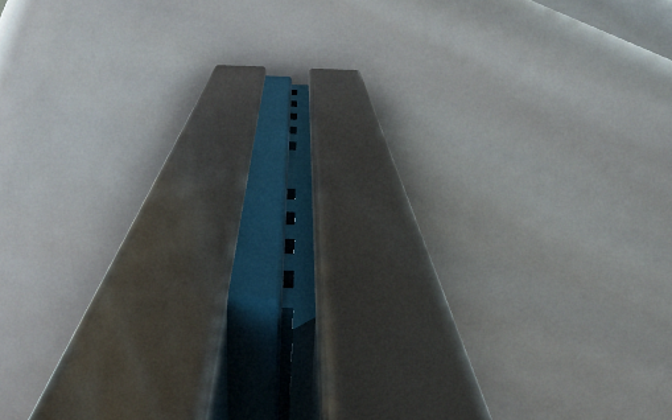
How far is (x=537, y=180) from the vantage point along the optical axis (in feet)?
0.299

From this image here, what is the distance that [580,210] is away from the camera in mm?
92

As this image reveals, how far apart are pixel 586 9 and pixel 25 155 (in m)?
0.186

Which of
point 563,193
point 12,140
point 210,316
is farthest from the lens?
point 563,193

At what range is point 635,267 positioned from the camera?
9.4 centimetres

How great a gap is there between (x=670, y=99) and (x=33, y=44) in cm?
9.1

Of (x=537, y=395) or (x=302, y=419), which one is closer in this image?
(x=302, y=419)

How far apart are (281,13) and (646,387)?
0.221ft

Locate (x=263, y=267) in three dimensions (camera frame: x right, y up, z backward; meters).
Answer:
(-0.004, -0.003, -0.041)

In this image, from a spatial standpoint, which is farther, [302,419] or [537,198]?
[537,198]

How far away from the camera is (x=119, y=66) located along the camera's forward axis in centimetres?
7.5

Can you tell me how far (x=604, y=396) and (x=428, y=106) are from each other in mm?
44

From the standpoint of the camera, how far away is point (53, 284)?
2.92 inches

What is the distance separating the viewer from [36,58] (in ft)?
0.238

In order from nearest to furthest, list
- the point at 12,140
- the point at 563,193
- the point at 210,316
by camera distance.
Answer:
1. the point at 210,316
2. the point at 12,140
3. the point at 563,193

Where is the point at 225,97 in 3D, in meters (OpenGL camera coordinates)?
(-0.011, 0.011, -0.068)

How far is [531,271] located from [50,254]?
58mm

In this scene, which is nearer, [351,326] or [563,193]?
[351,326]

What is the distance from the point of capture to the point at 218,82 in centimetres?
7.2

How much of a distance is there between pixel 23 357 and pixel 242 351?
49mm

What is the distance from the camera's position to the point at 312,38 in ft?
0.279

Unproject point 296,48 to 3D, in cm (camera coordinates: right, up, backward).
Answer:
(-0.5, 1.9, -8.4)

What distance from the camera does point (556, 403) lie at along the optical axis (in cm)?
9.1
